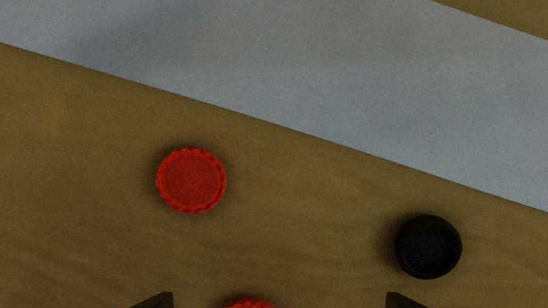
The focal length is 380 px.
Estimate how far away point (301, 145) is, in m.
0.176
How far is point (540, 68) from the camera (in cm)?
16.7
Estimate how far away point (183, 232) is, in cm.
18.5
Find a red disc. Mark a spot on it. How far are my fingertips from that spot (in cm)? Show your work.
Where the fingertips would meet: at (279, 300), depth ≈ 15.4 cm
Red disc: at (183, 184), depth ≈ 17.4 cm
Ahead = object depth - fingertip depth = 17.4 - 15.4 = 2.0 cm
Right of the fingertips ≈ -4.5 cm
Down from the fingertips ≈ -4.4 cm
Distance = sqrt(ahead^2 + right^2 + down^2) = sqrt(2.0^2 + (-4.5)^2 + (-4.4)^2) = 6.6 cm
